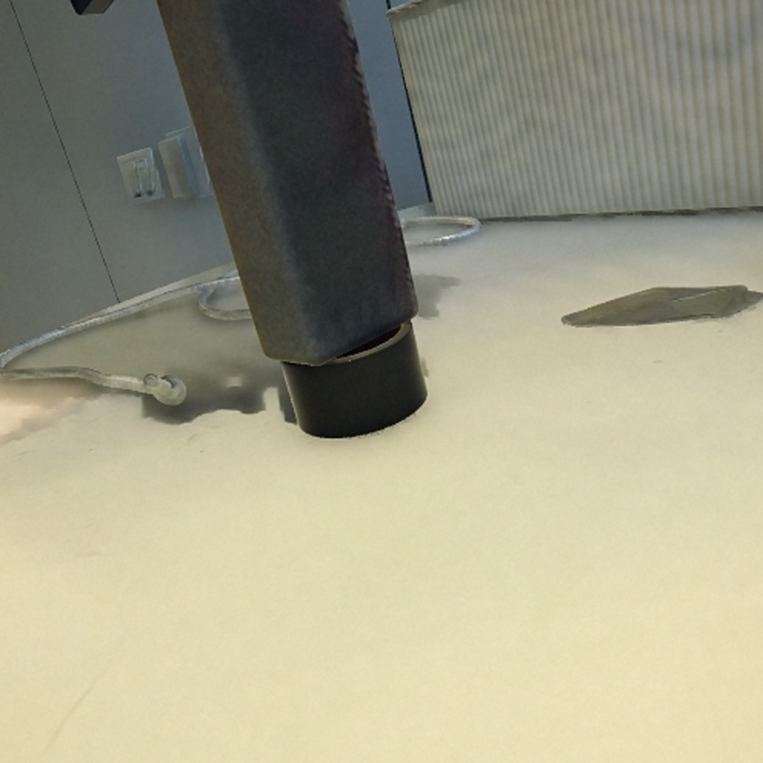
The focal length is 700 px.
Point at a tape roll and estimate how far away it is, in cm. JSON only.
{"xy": [389, 382], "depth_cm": 21.9}
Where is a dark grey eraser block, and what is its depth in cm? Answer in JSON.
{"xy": [303, 116], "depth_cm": 20.2}
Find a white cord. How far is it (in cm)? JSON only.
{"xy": [166, 386], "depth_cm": 27.0}
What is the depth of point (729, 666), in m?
0.112
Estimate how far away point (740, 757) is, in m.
0.098
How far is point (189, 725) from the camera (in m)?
0.125
